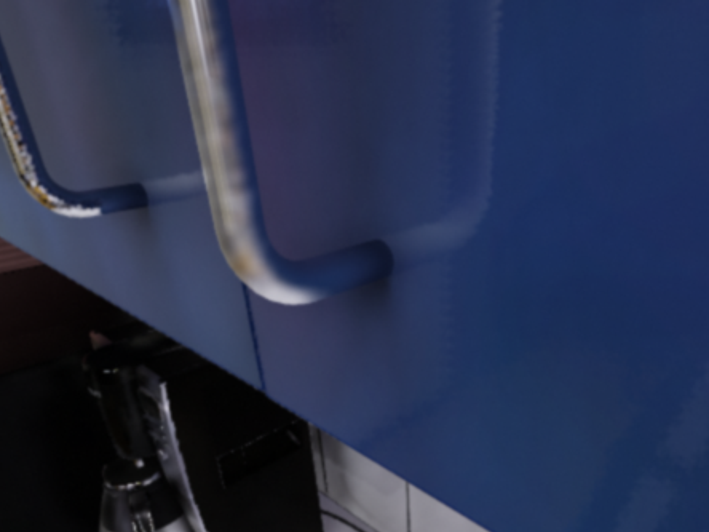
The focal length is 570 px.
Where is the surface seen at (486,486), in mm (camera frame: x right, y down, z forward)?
(25, 42, 99)

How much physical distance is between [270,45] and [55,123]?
141mm

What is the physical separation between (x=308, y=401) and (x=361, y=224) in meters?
0.055

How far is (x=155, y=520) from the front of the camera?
699 mm

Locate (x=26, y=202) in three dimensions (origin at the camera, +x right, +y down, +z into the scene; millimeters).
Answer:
(-149, -23, 296)

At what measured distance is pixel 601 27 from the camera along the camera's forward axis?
69 mm

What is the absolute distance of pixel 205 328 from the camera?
18.3 cm

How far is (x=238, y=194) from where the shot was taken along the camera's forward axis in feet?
0.275

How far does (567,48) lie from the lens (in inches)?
2.85

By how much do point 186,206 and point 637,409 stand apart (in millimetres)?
131

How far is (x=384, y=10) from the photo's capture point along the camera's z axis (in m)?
0.094

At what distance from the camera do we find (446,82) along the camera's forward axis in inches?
3.45

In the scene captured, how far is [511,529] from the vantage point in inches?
3.77

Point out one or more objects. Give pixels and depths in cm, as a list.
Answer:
- black coffee maker [253,504]: 72.9 cm

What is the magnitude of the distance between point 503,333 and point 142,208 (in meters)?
0.138
